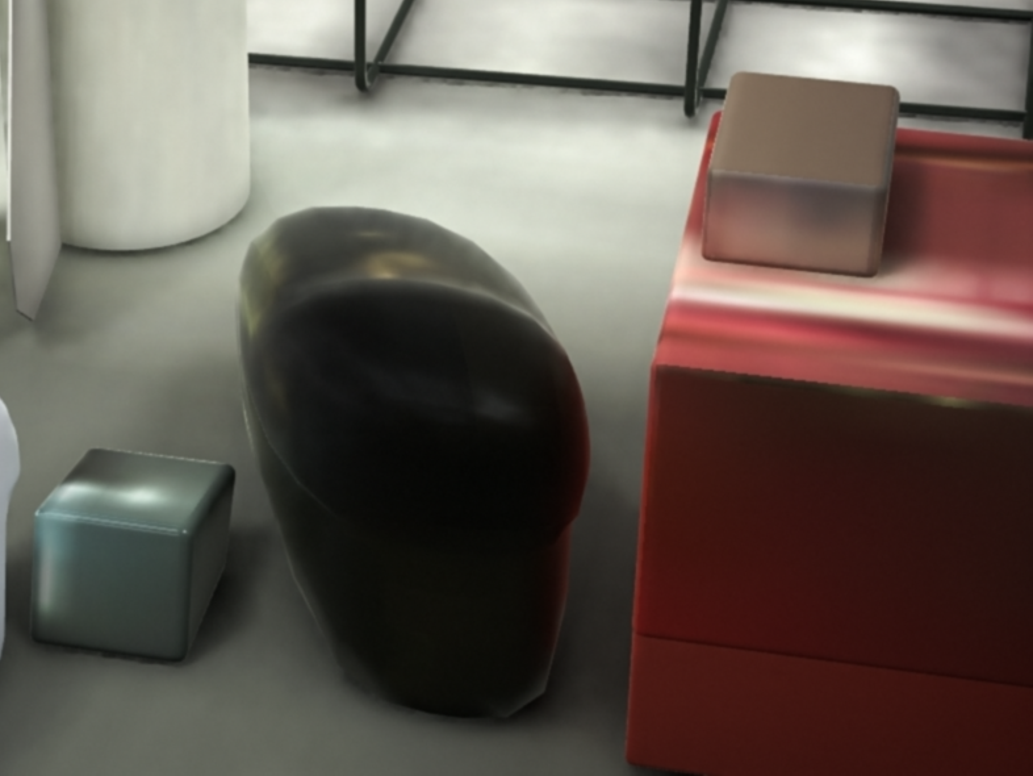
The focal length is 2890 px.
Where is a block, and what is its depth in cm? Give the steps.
Pixel: (818, 203)
Edge pixels: (709, 163), (889, 182)
Size in the image = sqrt((889 - 709)**2 + (182 - 163)**2) = 181 px
True size ~ 3.0 cm
Distance from the camera = focal length * true size / size in the image = 2890 * 3.0 / 181 = 47.9 cm
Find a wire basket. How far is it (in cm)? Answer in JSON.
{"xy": [367, 82], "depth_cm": 70.8}
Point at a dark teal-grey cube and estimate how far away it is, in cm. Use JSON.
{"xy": [121, 525], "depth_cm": 52.4}
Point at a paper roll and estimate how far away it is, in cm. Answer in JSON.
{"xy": [91, 99], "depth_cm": 63.0}
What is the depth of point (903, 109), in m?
0.703
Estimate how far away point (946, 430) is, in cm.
45.8
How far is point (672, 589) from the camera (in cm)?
48.2
